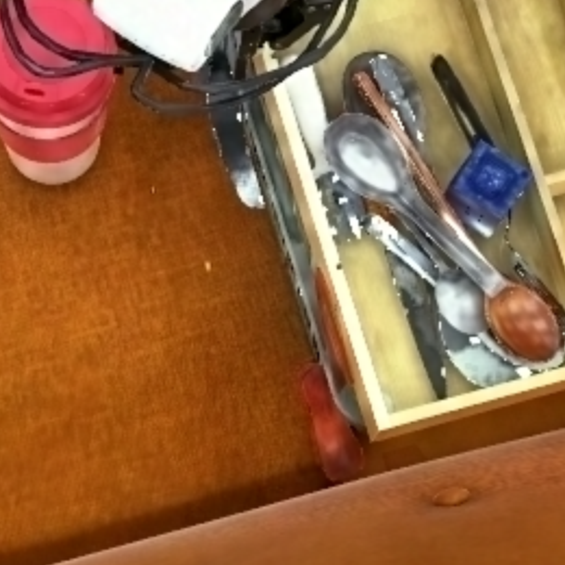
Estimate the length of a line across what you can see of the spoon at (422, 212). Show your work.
Actual span ~ 15.7 cm
Edges: (331, 121), (500, 290)
Span in the image = sqrt((500 - 331)**2 + (290 - 121)**2) = 239 px
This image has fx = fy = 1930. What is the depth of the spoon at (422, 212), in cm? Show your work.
Distance from the camera = focal length * actual span / span in the image = 1930 * 15.7 / 239 = 126.8 cm
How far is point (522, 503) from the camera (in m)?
1.117
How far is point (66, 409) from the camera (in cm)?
137.8
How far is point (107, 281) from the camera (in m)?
1.399
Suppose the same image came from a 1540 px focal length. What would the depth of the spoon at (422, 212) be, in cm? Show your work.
Distance from the camera = focal length * actual span / span in the image = 1540 * 15.7 / 239 = 101.2 cm
